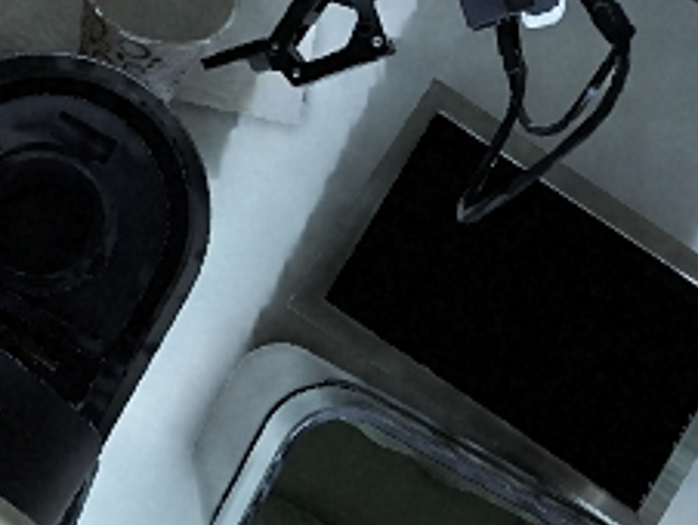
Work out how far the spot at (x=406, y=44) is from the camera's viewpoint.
66.0cm
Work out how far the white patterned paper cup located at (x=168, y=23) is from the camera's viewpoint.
57.7cm
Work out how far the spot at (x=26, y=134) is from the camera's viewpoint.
33.7cm
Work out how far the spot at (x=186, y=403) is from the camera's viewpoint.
63.8cm
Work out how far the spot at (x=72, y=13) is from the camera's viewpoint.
59.9cm
